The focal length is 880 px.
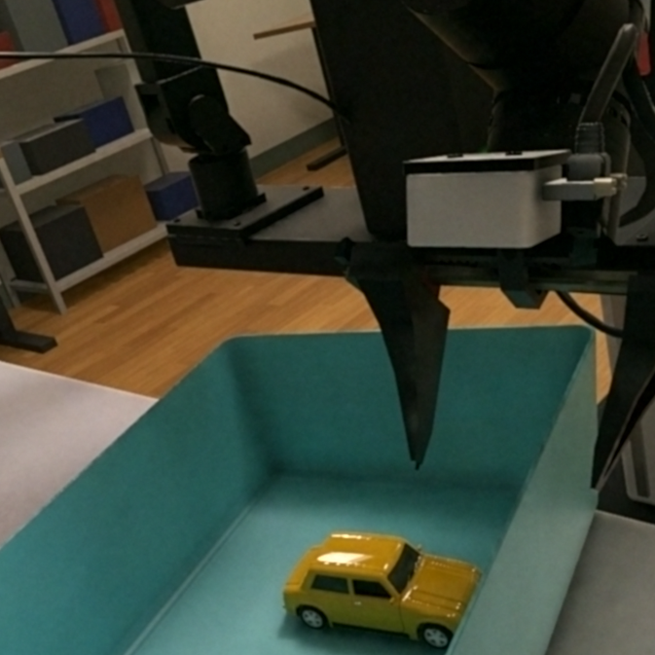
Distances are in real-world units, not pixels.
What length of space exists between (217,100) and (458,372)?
42.5 cm

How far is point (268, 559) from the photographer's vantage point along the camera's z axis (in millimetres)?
538

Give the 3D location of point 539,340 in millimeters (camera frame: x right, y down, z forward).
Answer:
(118, 7, 498)

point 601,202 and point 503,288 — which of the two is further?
point 503,288

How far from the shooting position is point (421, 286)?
1.247 feet

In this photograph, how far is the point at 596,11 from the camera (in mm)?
344

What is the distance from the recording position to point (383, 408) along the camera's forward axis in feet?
1.855

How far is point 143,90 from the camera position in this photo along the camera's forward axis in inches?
32.71

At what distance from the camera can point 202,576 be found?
0.538m

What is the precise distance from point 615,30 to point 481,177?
0.119 metres

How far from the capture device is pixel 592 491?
0.492 m

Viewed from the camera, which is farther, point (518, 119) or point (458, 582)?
point (458, 582)

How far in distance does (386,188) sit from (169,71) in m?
0.240

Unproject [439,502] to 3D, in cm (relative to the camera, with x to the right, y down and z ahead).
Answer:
(6.9, 10.9, 54.7)

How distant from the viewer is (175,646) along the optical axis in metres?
0.486

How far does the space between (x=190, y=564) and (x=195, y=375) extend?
120mm

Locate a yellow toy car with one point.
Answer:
(389, 571)

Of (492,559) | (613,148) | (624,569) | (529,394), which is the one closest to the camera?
(492,559)
